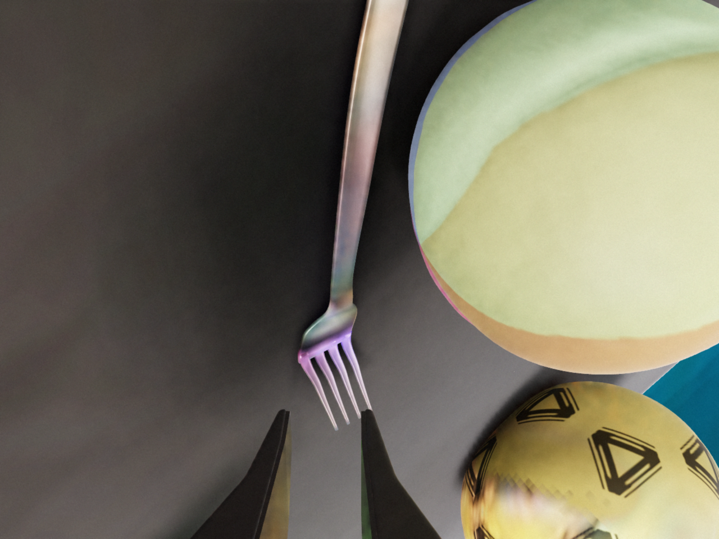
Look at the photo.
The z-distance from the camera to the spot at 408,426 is 38.6 centimeters.
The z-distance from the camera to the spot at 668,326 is 17.8 centimeters.
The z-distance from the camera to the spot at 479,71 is 18.3 centimeters.
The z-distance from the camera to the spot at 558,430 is 42.8 centimeters.
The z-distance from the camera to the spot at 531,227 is 17.1 centimeters.
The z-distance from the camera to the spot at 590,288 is 17.2 centimeters.
